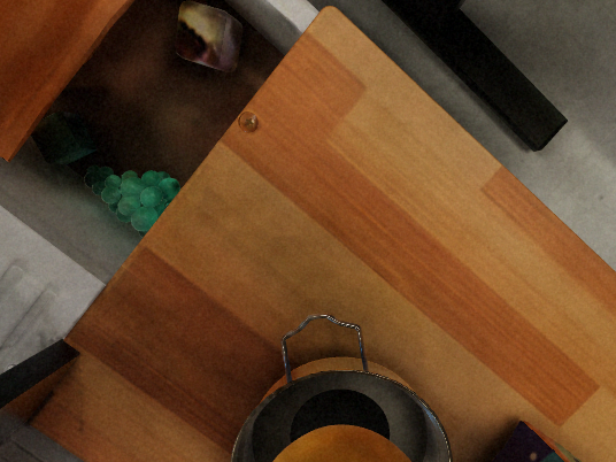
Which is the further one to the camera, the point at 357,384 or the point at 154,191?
the point at 154,191

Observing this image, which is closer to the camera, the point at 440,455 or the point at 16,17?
the point at 440,455

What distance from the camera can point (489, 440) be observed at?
0.197 meters

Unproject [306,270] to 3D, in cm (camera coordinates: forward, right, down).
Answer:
(19.4, 0.0, 1.9)

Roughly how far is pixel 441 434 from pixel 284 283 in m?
0.100

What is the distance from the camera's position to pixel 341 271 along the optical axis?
19.3 cm

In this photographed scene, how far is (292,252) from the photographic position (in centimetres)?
19.3

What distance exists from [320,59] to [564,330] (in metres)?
0.175

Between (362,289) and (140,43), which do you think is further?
(140,43)

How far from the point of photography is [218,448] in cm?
20.4

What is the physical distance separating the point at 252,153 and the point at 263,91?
27mm

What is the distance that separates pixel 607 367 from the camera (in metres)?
0.190

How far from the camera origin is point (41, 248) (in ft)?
0.656

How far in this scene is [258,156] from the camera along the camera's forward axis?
0.190 meters

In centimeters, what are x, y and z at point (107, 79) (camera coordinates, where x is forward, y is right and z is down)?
(28.6, -12.8, -9.7)

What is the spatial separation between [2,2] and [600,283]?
30.7cm

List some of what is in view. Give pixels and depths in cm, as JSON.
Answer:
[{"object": "dark green block", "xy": [69, 138], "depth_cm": 27.0}, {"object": "small mottled block", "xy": [205, 40], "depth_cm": 24.3}]

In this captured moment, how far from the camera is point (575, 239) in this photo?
18.6 centimetres
